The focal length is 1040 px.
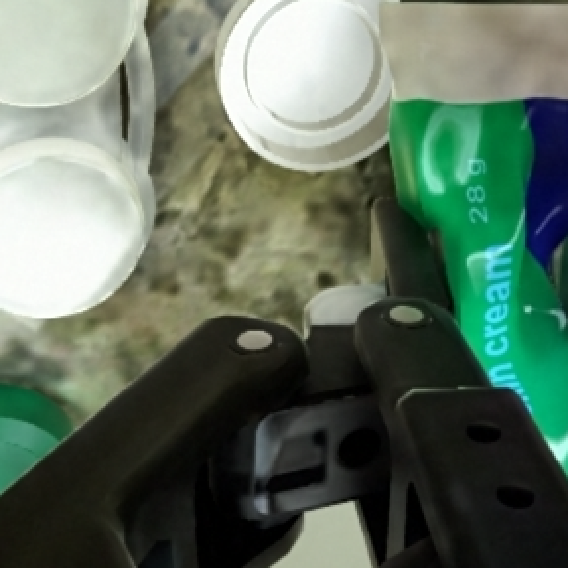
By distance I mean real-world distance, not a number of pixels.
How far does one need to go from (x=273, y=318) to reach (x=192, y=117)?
4.1 cm

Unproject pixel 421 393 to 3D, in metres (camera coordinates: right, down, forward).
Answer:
(0.013, 0.010, 0.101)

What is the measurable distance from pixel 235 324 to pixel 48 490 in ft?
0.111

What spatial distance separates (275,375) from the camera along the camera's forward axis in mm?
113

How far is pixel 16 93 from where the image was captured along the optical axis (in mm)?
137

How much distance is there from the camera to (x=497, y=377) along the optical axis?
6.53 inches

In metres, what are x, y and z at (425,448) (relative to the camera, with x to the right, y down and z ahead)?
(0.013, 0.015, 0.094)

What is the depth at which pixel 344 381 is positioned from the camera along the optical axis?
4.76 inches

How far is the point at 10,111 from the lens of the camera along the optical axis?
14.5 cm

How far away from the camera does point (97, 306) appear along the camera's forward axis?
0.173 meters

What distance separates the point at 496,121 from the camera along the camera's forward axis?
14.3cm

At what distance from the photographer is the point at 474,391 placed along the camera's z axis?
101mm

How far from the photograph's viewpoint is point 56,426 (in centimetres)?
17.5

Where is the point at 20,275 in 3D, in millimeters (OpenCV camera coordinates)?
(-39, -1, 154)
